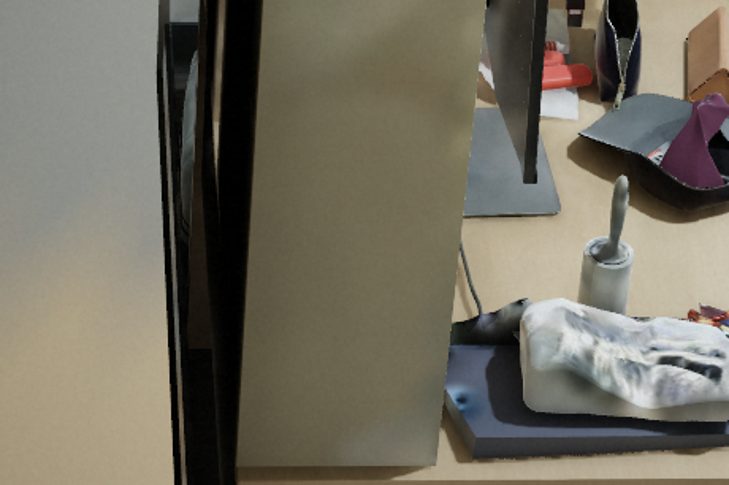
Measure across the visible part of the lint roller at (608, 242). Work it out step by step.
Real size: about 5.4 cm
Edges: (588, 240), (630, 246)
Apparent size = sqrt((630 - 588)^2 + (246 - 240)^2) = 42 px
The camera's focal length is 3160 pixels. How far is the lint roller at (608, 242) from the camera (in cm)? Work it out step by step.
Depth = focal length * real size / apparent size = 3160 * 5.4 / 42 = 406.3 cm
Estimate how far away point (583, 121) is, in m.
4.413
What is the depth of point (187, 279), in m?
5.094
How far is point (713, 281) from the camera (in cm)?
414.6
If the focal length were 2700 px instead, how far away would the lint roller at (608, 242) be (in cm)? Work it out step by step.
Depth = focal length * real size / apparent size = 2700 * 5.4 / 42 = 347.1 cm
